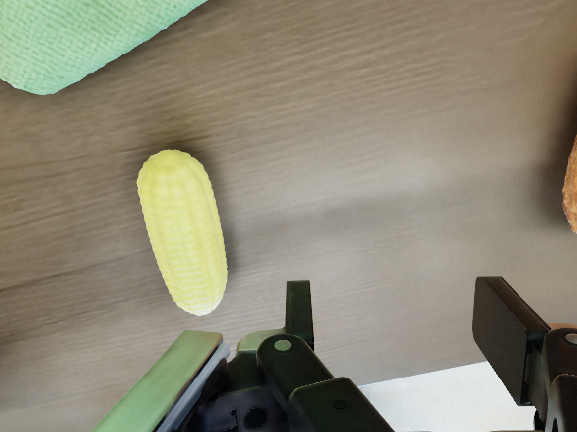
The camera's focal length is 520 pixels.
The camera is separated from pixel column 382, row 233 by 0.273 m.
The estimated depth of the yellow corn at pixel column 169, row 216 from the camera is 0.215 m.
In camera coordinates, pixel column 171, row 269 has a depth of 0.236 m.
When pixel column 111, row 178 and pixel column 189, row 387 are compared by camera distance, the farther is pixel column 111, row 178.
